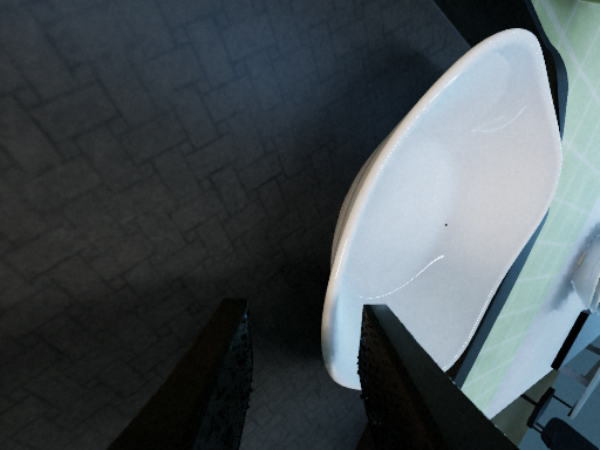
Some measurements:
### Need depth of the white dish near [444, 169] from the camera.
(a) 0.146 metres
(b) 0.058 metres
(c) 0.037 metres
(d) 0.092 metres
(a) 0.146 metres

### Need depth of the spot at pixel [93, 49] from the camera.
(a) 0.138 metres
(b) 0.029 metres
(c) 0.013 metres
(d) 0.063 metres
(d) 0.063 metres

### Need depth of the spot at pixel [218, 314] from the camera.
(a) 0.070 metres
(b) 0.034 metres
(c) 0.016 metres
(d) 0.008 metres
(a) 0.070 metres

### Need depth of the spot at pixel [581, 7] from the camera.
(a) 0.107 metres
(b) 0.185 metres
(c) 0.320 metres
(b) 0.185 metres

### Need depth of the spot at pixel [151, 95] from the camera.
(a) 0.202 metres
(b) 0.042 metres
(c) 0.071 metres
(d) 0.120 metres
(c) 0.071 metres

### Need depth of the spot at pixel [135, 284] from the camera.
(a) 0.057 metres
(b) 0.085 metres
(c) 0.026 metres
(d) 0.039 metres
(b) 0.085 metres

